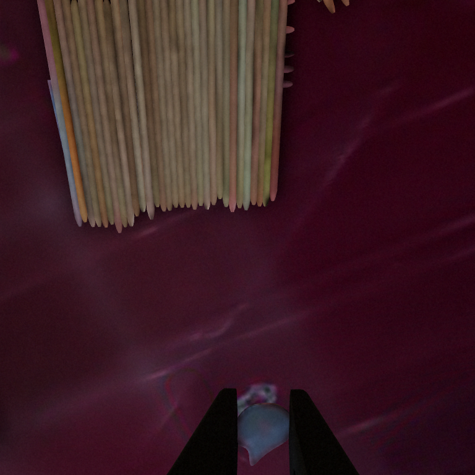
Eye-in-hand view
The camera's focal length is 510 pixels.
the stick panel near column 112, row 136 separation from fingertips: 0.078 m.
